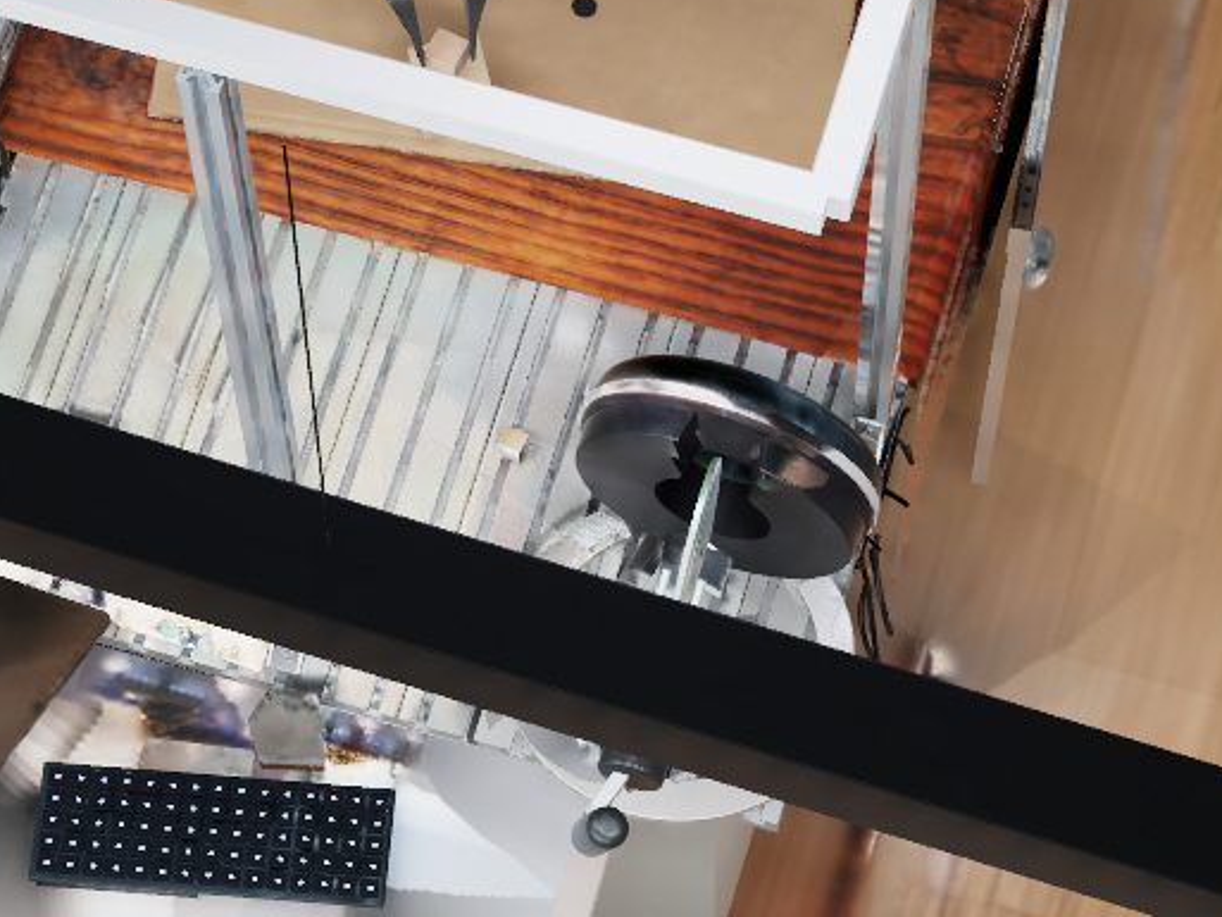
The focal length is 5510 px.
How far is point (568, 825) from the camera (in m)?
4.431
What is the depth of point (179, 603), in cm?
292.4
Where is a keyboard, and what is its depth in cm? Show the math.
Position in the image: (270, 839)
Edge pixels: (35, 823), (390, 851)
Size in the image = √((390 − 35)² + (851 − 823)²) = 356 px
Actual size ≈ 28.4 cm
Distance from the camera = focal length × actual size ÷ size in the image = 5510 × 28.4 ÷ 356 = 439.6 cm
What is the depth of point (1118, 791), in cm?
284.0
